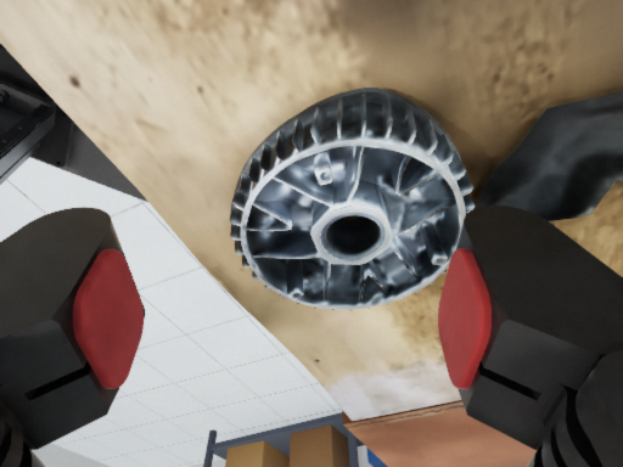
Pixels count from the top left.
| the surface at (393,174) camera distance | 15.8 cm |
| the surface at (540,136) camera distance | 15.8 cm |
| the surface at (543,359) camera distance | 8.2 cm |
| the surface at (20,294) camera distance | 8.9 cm |
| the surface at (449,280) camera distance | 11.3 cm |
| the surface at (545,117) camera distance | 15.1 cm |
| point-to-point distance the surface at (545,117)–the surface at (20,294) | 17.9 cm |
